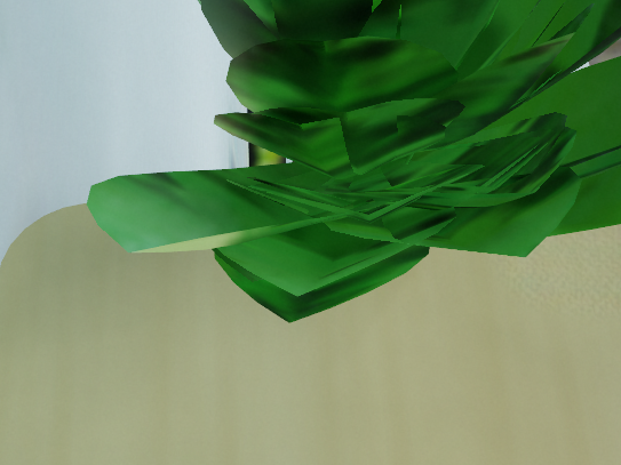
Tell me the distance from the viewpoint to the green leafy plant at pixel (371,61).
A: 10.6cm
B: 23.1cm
B
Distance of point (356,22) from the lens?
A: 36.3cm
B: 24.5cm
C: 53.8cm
B
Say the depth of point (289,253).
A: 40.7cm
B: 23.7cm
B
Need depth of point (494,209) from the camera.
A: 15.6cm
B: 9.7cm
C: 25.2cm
C
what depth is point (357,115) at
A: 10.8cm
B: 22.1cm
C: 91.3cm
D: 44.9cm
B
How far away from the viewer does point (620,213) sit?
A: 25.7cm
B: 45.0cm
A
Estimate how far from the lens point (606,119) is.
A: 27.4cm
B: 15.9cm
A
